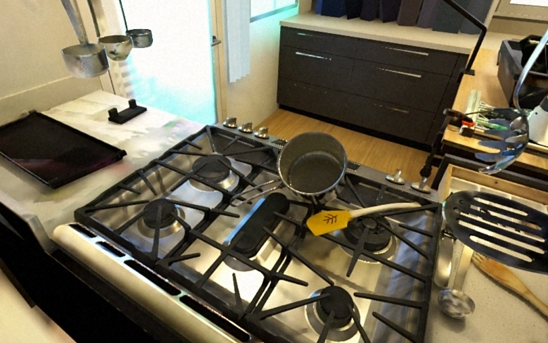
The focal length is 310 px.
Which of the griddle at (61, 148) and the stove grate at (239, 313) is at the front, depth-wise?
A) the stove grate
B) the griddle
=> A
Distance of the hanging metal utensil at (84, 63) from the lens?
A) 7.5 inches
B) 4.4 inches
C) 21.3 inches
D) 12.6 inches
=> C
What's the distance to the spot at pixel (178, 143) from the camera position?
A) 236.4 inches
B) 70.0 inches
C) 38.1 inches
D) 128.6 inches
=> C
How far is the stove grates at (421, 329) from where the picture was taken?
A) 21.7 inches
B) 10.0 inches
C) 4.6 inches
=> A
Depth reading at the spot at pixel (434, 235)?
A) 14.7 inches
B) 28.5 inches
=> B
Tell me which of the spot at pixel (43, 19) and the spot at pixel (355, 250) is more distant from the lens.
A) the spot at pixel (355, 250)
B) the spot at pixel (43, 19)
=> B
